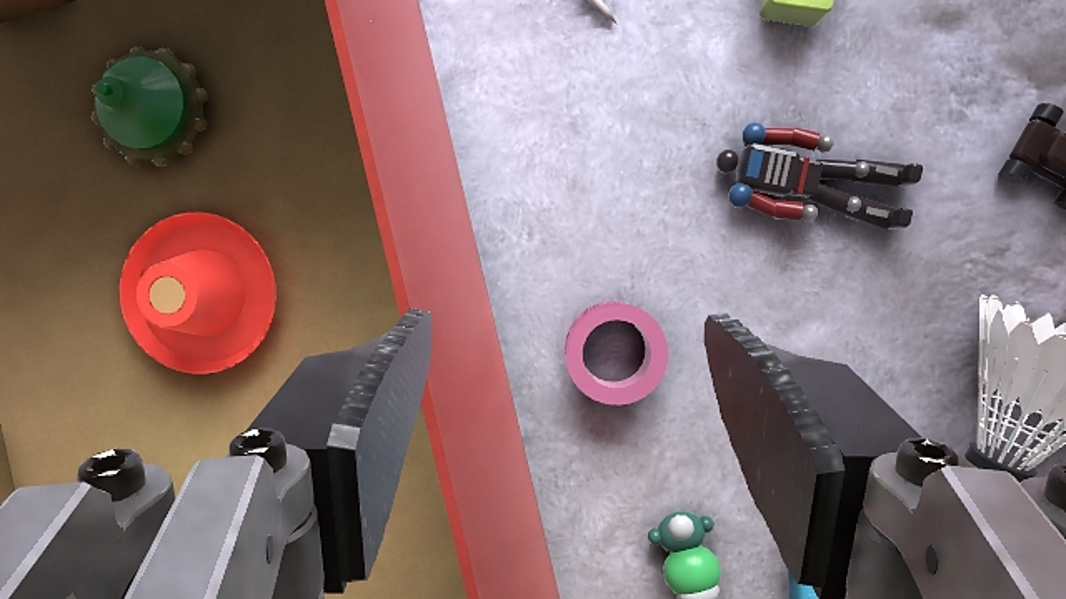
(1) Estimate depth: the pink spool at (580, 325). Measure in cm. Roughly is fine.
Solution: 28 cm from the camera.
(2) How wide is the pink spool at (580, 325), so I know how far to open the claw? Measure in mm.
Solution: Approximately 42 mm.
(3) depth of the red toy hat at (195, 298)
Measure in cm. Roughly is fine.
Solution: Looks like 26 cm.
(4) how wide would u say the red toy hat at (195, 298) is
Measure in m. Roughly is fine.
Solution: It's about 0.06 m across.
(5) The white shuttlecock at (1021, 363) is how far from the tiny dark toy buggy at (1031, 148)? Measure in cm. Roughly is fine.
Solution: About 9 cm, straight-line.
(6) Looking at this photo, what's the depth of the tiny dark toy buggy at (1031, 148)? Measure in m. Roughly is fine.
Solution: Close to 0.28 m.
